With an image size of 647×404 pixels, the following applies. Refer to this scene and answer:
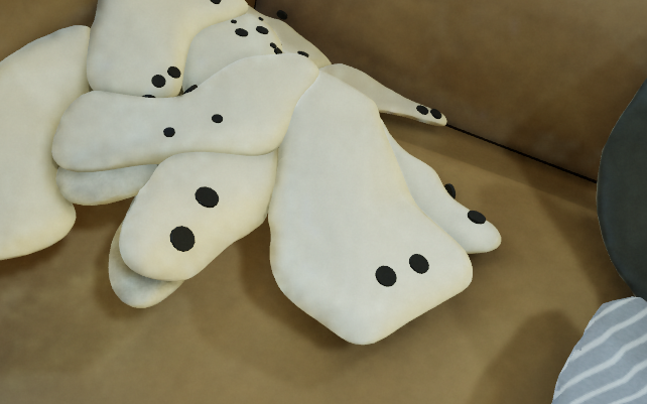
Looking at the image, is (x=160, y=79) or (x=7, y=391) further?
(x=160, y=79)

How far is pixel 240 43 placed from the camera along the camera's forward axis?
1.146 ft

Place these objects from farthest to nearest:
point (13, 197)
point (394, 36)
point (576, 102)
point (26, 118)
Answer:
point (394, 36), point (576, 102), point (26, 118), point (13, 197)

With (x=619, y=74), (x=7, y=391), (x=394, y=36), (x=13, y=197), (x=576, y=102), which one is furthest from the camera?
(x=394, y=36)

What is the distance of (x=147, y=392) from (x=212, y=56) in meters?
0.19

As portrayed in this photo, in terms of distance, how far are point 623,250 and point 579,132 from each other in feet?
0.52

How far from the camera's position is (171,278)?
23.8cm

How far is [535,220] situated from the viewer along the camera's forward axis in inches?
13.93

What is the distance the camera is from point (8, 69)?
0.29m

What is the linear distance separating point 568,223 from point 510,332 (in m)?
0.11

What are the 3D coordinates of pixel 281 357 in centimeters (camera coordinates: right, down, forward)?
(-1.9, 7.0, 26.3)

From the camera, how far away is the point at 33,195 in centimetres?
27.2

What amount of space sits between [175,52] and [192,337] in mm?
156

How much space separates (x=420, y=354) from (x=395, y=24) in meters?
0.28

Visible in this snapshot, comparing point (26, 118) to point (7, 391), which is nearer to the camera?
point (7, 391)

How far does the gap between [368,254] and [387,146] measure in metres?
0.08

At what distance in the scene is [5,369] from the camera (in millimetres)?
254

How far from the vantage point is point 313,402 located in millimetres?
246

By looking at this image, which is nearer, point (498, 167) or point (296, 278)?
point (296, 278)

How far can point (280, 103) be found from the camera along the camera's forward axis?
12.28 inches

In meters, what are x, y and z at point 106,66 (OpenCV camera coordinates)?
(-0.112, -0.070, 0.303)

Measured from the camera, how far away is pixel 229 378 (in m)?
0.25

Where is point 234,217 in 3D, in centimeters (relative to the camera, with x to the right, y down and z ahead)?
(-4.0, 0.7, 26.5)
